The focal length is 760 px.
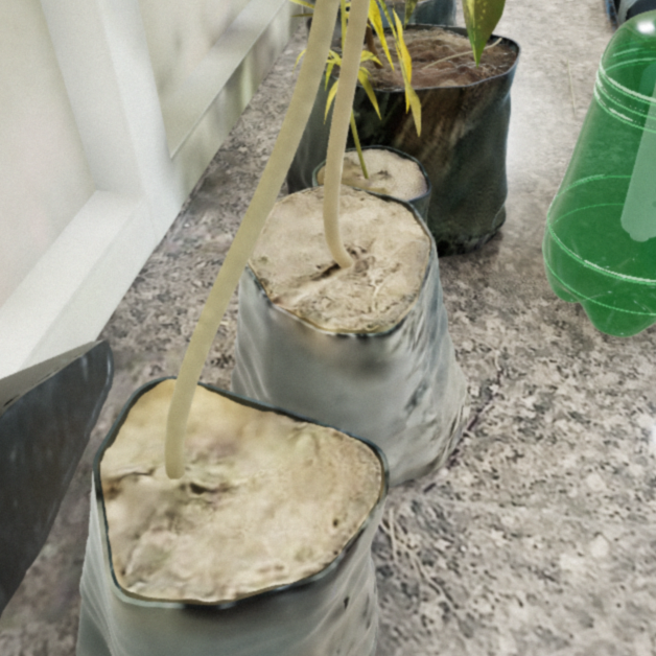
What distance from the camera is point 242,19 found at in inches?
29.24

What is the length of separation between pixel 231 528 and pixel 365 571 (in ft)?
0.197

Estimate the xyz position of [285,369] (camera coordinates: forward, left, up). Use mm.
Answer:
(338, 18, -18)

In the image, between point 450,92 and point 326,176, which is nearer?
point 326,176

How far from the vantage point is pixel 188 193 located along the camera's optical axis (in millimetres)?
591

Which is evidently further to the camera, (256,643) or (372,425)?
(372,425)

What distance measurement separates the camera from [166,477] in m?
0.252

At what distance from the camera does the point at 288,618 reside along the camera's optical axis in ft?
0.763

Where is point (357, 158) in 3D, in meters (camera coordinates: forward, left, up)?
(0.481, -0.019, 0.106)

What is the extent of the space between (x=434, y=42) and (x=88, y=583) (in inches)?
16.55

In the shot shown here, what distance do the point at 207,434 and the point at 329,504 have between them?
54 mm

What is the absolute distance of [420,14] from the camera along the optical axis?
59.2 centimetres

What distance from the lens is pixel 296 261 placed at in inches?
13.68

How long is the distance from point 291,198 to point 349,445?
16.1 centimetres

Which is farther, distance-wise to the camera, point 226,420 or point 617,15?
point 617,15

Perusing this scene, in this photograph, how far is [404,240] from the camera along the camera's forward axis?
0.351 m

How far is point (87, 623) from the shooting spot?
0.304 meters
